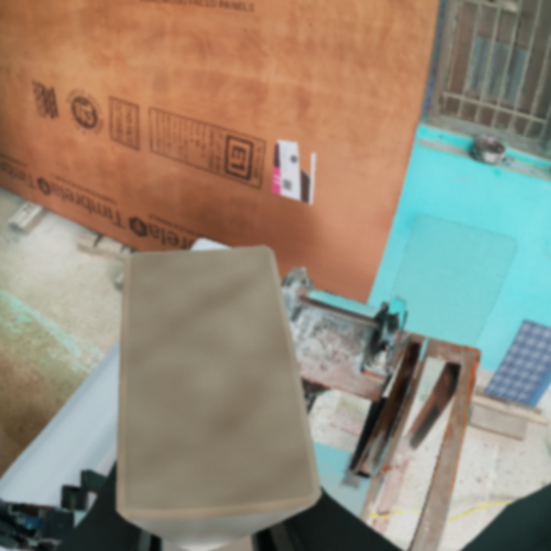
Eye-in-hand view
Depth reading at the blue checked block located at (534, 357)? Close to 148.3 cm.
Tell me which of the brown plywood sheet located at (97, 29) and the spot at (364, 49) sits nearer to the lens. The spot at (364, 49) is nearer the lens.
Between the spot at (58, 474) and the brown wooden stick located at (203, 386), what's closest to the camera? The brown wooden stick located at (203, 386) sits closer.
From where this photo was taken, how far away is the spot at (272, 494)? Somewhere near 4.1 cm.
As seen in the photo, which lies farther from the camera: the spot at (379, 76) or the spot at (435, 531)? The spot at (379, 76) is the more distant one.
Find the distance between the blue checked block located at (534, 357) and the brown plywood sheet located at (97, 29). 196.8 cm
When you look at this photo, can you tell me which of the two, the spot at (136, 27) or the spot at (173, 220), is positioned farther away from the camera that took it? That's the spot at (173, 220).
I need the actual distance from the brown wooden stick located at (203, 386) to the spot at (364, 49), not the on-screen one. It's about 114.8 cm.
